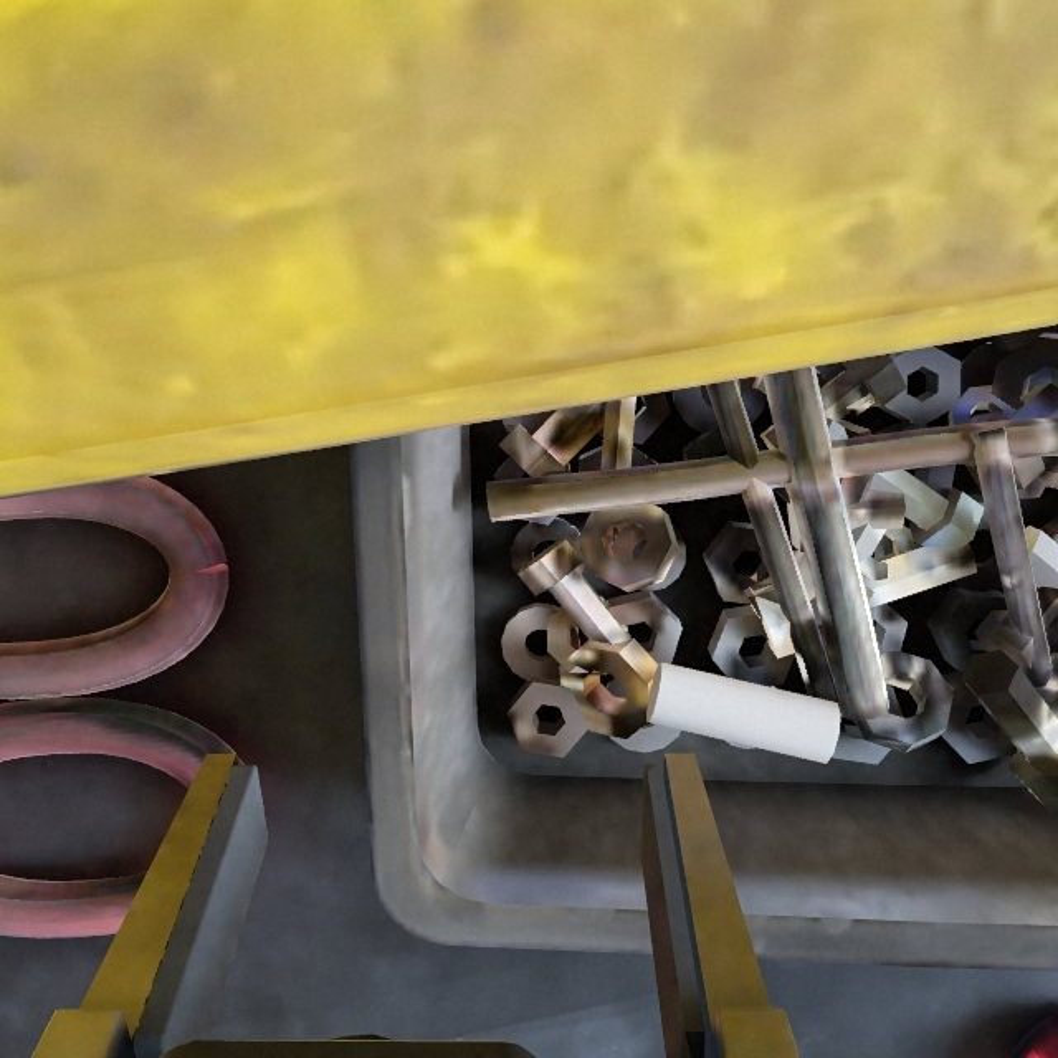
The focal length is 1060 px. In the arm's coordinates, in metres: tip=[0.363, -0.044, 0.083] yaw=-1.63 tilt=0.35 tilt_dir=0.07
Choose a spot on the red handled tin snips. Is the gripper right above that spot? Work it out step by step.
Red handled tin snips: pixel (103, 719)
Where the gripper would land: (499, 638)
Offset right in the picture ≈ -0.089 m
Offset up in the picture ≈ -0.018 m
Picture right, in the arm's axes = (cos(yaw), sin(yaw)) = (cos(-1.63), sin(-1.63)) = (-0.059, -0.998)
Picture up, in the arm's axes = (-sin(yaw), cos(yaw)) = (0.998, -0.059)
Move = offset right · picture right + offset up · picture up = -0.089 · (-0.059, -0.998) + (-0.018) · (0.998, -0.059) = (-0.013, 0.090) m
Goal = tip + move = (0.363, -0.044) + (-0.013, 0.090) = (0.350, 0.046) m
Distance to move = √((-0.013)² + 0.090²) = 0.091 m
Lined up (within 0.02 m)? 0.091 ≥ 0.02, so no
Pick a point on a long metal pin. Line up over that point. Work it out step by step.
Long metal pin: pixel (710, 478)
Where the gripper would land: (499, 638)
Offset right in the picture ≈ 0.042 m
Offset up in the picture ≈ 0.039 m
Picture right, in the arm's axes = (cos(yaw), sin(yaw)) = (cos(-1.63), sin(-1.63)) = (-0.059, -0.998)
Picture up, in the arm's axes = (-sin(yaw), cos(yaw)) = (0.998, -0.059)
Move = offset right · picture right + offset up · picture up = 0.042 · (-0.059, -0.998) + 0.039 · (0.998, -0.059) = (0.036, -0.044) m
Goal = tip + move = (0.363, -0.044) + (0.036, -0.044) = (0.399, -0.088) m
Distance to move = √(0.036² + (-0.044)²) = 0.057 m
Lined up before moving (within 0.02 m)? 0.057 ≥ 0.02, so no
